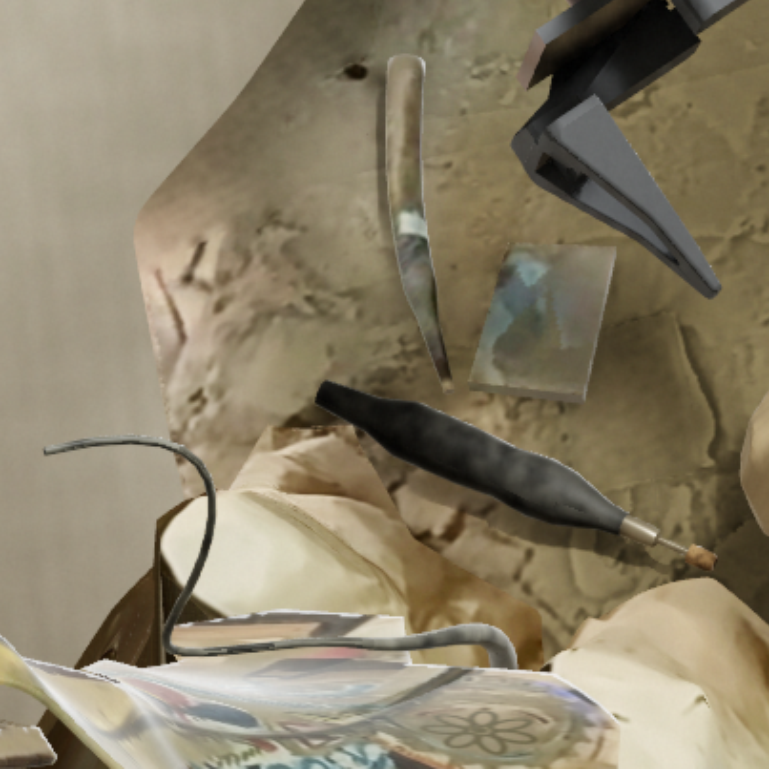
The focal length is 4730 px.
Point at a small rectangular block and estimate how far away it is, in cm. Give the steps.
Pixel: (558, 355)
Edge pixels: (489, 307), (598, 330)
Apparent size = √((598 - 489)² + (330 - 307)²) = 111 px
True size ≈ 4.2 cm
Depth = focal length · true size / apparent size = 4730 · 4.2 / 111 = 179.0 cm
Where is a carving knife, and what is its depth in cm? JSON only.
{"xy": [416, 268], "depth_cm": 174.6}
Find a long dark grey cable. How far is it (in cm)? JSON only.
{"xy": [508, 659], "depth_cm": 143.6}
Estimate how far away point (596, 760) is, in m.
1.33
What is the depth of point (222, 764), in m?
1.28
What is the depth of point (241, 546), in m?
1.58
